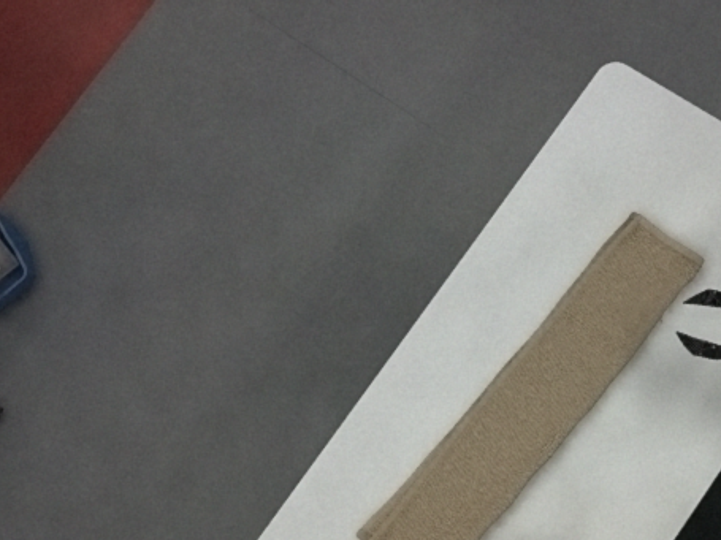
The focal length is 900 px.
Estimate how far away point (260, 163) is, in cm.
261.8
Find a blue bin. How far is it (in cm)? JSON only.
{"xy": [26, 257], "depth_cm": 259.9}
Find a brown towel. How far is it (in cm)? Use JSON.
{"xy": [530, 415], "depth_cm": 160.1}
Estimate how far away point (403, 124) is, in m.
2.60
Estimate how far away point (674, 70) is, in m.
2.54
